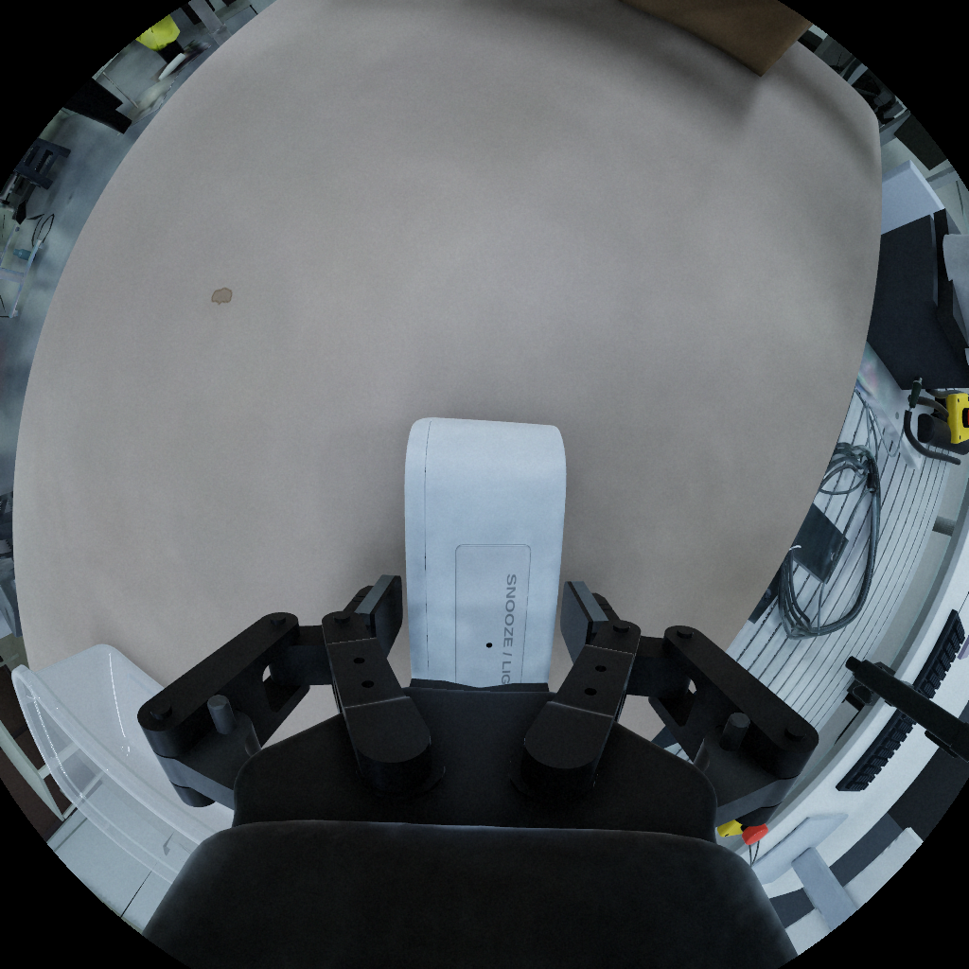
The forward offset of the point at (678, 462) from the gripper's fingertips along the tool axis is 1.5 inches.
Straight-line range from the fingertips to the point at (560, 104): 10.8 inches.
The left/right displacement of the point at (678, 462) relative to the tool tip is 3.8 inches right.
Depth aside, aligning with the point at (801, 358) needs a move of 7.3 inches right and 4.6 inches up.
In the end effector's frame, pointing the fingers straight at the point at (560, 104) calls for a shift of 1.8 inches right and 10.5 inches up.
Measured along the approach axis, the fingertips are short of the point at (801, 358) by 1.5 inches.
